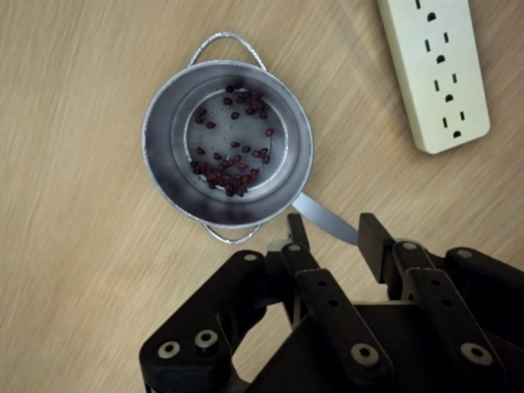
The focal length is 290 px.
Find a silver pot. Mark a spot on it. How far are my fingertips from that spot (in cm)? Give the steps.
Where the fingertips would meet: at (328, 228), depth ≈ 16.8 cm
Silver pot: at (166, 128), depth ≈ 24.3 cm
Forward = object depth − fingertip depth = 24.3 − 16.8 = 7.5 cm
Right of the fingertips ≈ -11.7 cm
Down from the fingertips ≈ -7.4 cm
Straight-line distance = √(forward² + right² + down²) = √(7.5² + (-11.7)² + (-7.4)²) = 15.7 cm
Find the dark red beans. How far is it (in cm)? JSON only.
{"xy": [238, 189], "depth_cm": 26.9}
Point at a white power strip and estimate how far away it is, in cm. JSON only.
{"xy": [439, 47], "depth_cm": 21.2}
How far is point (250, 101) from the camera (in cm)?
24.8
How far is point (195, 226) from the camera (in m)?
0.298
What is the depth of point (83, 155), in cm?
27.9
